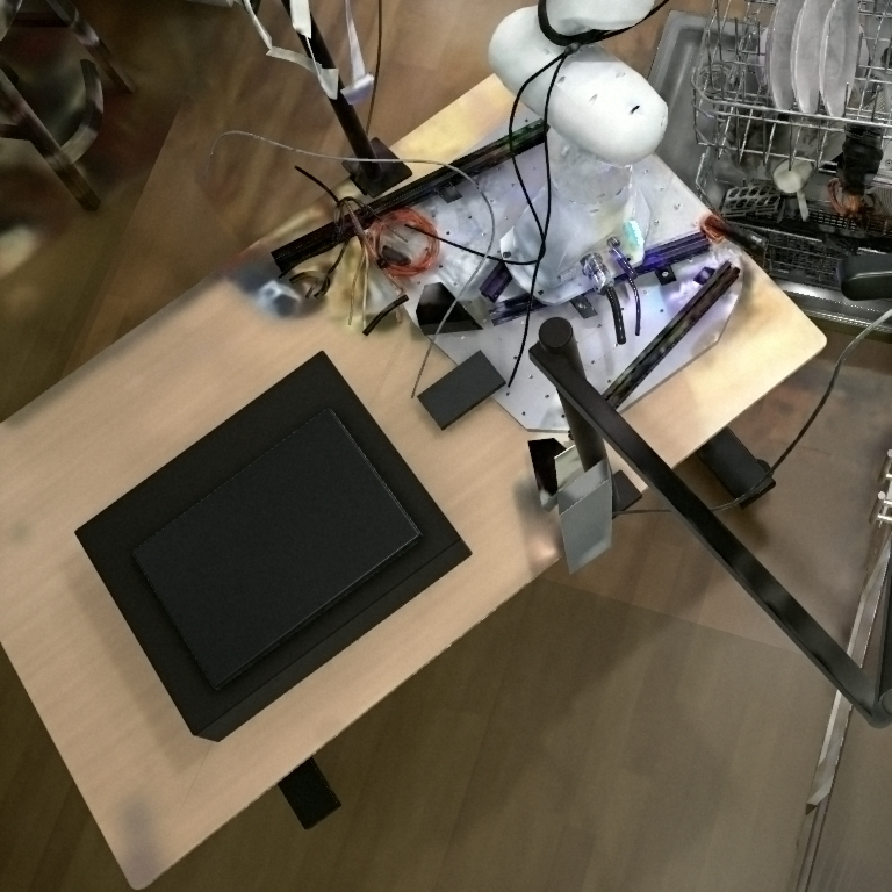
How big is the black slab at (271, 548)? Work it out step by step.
True span ≈ 34.0 cm
Opposite edges: (173, 622), (376, 472)
Span in pixels = √((376 − 173)² + (622 − 472)²) = 252 px
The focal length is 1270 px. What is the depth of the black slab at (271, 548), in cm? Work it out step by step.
Depth = focal length × true span ÷ span in pixels = 1270 × 34.0 ÷ 252 = 171.3 cm
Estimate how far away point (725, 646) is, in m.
2.369
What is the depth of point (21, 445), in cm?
198.1
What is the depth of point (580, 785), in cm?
234.2
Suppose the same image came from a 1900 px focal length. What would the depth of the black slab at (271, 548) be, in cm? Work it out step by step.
Depth = focal length × true span ÷ span in pixels = 1900 × 34.0 ÷ 252 = 256.3 cm
